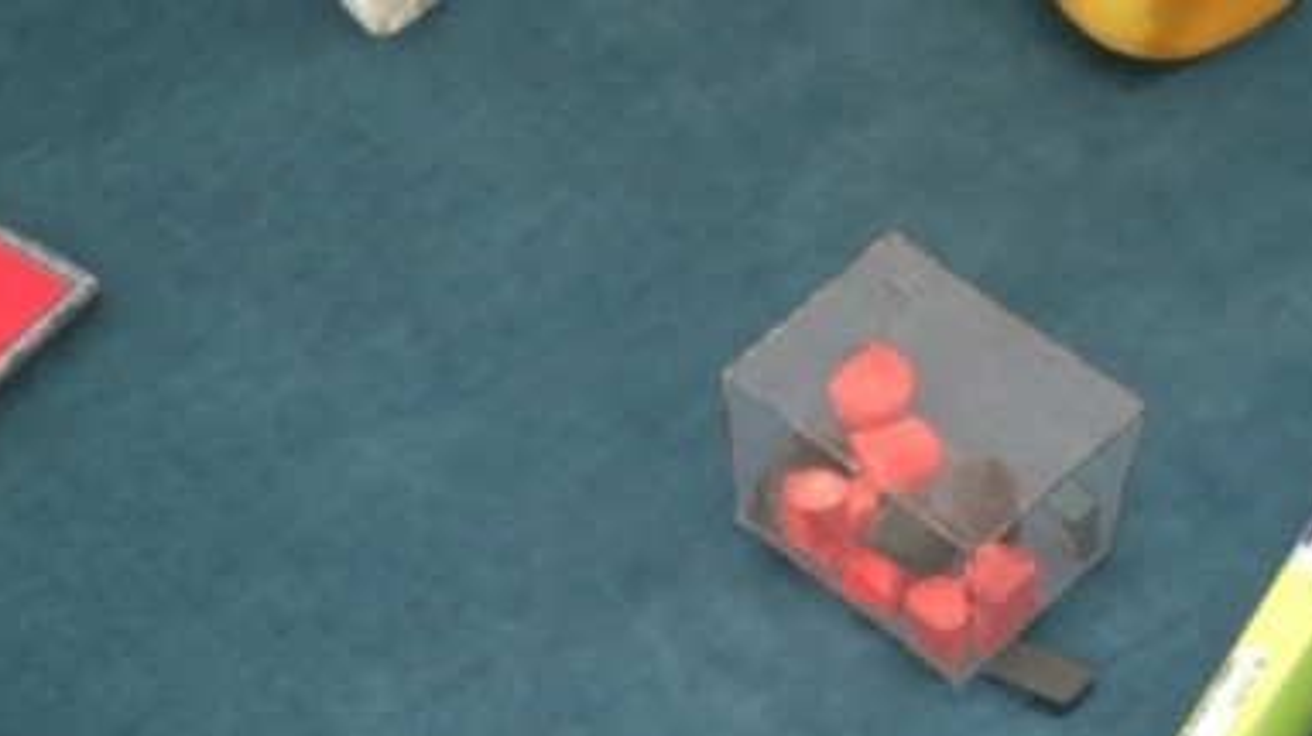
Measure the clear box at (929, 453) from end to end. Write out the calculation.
True size ≈ 12.9 cm
Endpoints: (771, 333), (1084, 571)
Size in the image = √((1084 − 771)² + (571 − 333)²) = 393 px
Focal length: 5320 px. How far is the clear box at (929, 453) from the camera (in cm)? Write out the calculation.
Distance = focal length × true size / size in the image = 5320 × 12.9 / 393 = 174.6 cm
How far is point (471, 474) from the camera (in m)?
1.78
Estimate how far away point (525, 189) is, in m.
1.85
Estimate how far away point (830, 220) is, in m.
1.84
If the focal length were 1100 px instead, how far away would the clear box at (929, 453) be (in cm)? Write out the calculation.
Distance = focal length × true size / size in the image = 1100 × 12.9 / 393 = 36.1 cm
